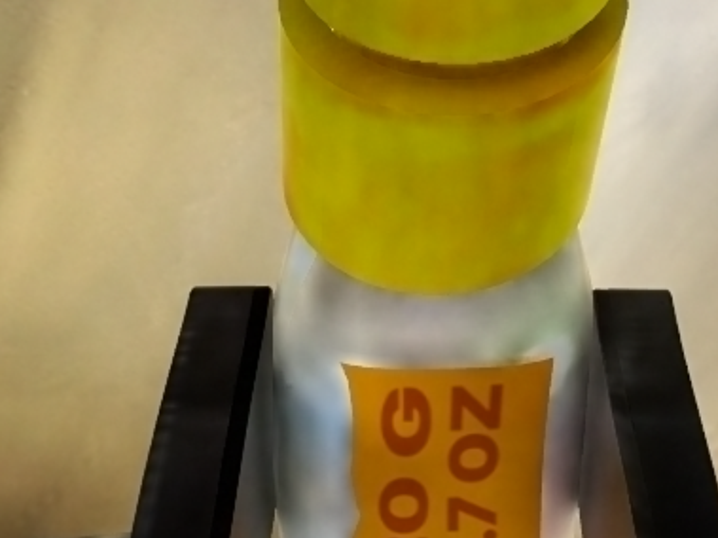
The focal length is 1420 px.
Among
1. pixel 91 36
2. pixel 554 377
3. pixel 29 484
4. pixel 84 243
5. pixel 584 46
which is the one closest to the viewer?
pixel 584 46

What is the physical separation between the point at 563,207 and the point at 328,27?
0.020 meters

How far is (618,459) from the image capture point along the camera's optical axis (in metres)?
0.105

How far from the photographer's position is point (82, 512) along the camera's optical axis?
10.41 inches

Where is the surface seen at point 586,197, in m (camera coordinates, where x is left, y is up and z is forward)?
(-0.016, 0.005, 0.100)

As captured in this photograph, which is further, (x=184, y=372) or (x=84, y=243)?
(x=84, y=243)

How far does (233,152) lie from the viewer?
21.2 centimetres

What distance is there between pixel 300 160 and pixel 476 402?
0.027 m

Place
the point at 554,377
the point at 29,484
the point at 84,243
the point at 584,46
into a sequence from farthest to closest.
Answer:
the point at 29,484 → the point at 84,243 → the point at 554,377 → the point at 584,46

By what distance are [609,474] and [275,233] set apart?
0.390 feet

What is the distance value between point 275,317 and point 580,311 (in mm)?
24

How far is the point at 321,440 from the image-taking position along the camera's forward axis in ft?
0.378

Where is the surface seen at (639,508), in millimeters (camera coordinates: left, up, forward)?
(-20, -17, 100)

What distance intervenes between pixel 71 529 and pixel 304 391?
0.168m

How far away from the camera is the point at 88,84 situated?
205 millimetres

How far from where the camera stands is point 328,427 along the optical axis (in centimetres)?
11.4

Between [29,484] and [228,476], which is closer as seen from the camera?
[228,476]

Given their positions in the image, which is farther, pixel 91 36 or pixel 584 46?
pixel 91 36

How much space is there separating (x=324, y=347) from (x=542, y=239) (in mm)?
21

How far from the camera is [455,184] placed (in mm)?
90

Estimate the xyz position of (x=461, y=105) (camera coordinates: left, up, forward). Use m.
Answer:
(-0.006, 0.010, 0.087)

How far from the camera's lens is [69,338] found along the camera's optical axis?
0.777 ft

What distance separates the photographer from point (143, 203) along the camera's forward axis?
219 mm
